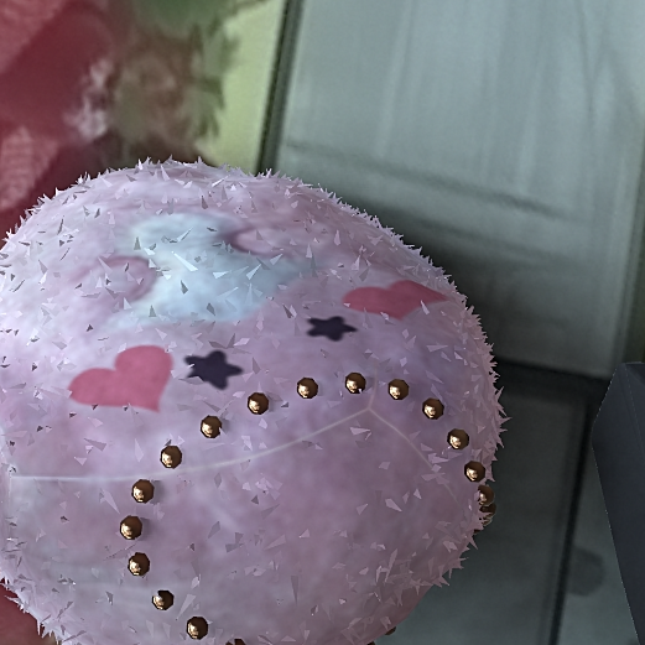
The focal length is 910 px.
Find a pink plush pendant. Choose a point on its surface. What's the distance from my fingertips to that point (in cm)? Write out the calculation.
Where the fingertips would meet: pixel (253, 402), depth ≈ 11.3 cm
Pink plush pendant: pixel (320, 383), depth ≈ 9.5 cm
Forward = object depth − fingertip depth = 9.5 − 11.3 = -1.8 cm
Right of the fingertips ≈ 0.6 cm
Down from the fingertips ≈ -0.6 cm
Straight-line distance = √(forward² + right² + down²) = √((-1.8)² + 0.6² + (-0.6)²) = 2.0 cm
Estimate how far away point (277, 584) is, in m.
0.09
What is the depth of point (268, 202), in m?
0.12
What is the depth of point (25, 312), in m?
0.10
